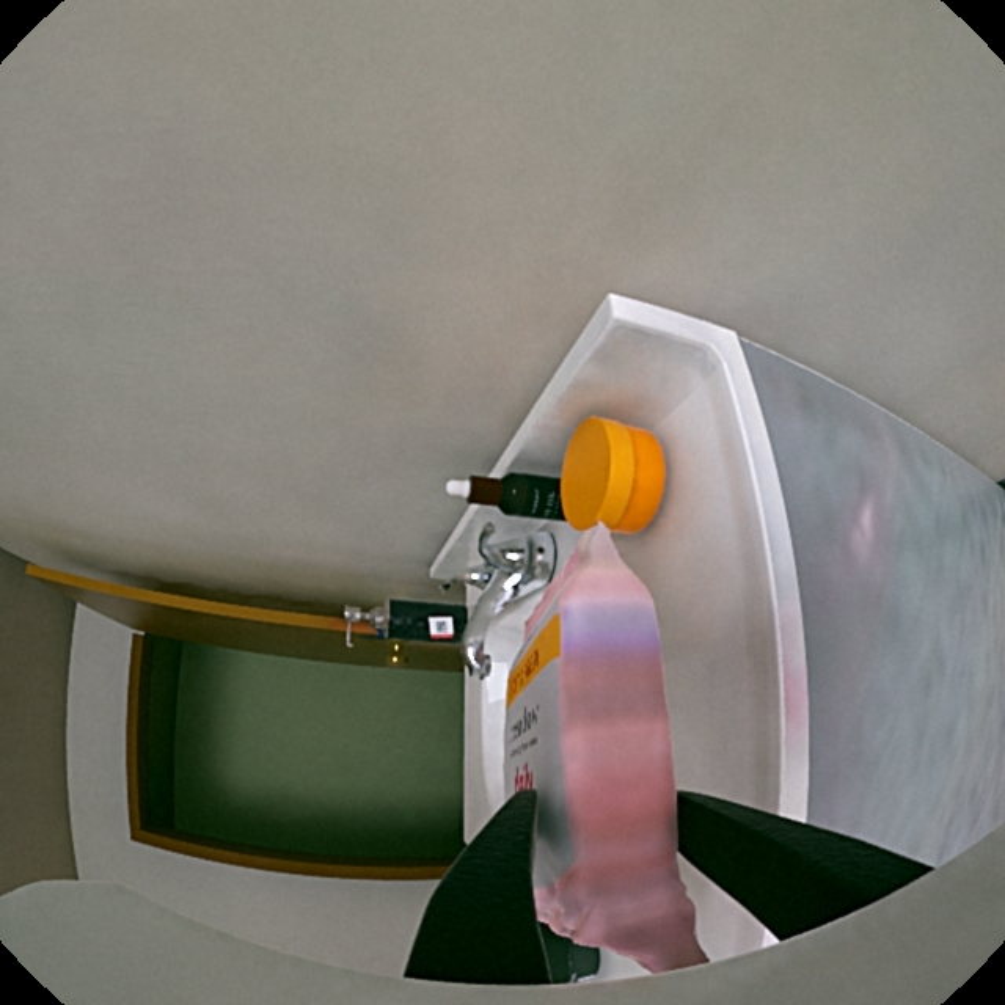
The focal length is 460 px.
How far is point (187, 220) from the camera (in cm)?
16.6
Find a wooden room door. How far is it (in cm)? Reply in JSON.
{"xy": [281, 638], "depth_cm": 119.3}
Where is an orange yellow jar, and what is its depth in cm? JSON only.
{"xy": [650, 476], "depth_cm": 26.3}
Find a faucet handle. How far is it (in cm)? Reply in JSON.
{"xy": [518, 553], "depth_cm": 42.0}
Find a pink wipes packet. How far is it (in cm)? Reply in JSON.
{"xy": [613, 691], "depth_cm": 12.3}
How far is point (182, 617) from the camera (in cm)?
103.0
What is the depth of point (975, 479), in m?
0.356
